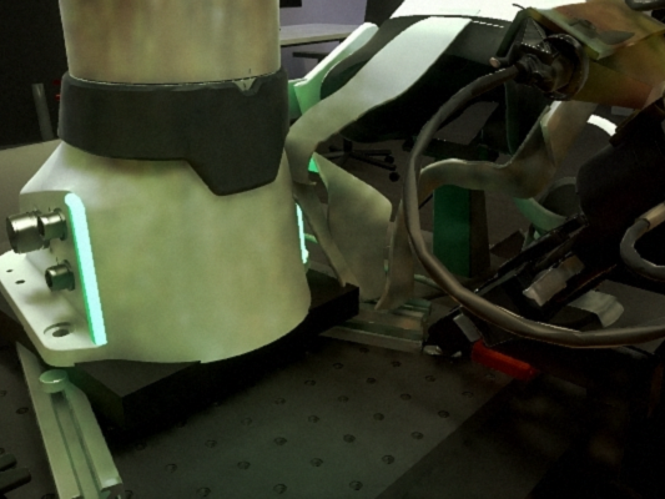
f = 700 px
3D distance between point 347,436 and point 555,352: 13.2 cm
estimated depth of point 167,354: 36.0 cm
straight-line distance point 567,208 to point 660,85: 21.9 cm
farther object (point 567,208 | point 660,85): Point 567,208
camera range to point 146,197: 34.2 cm
point 555,352 distance from viewpoint: 40.6 cm
depth reading for point 347,436: 37.0 cm
point 593,358–point 167,354 distance: 22.9 cm
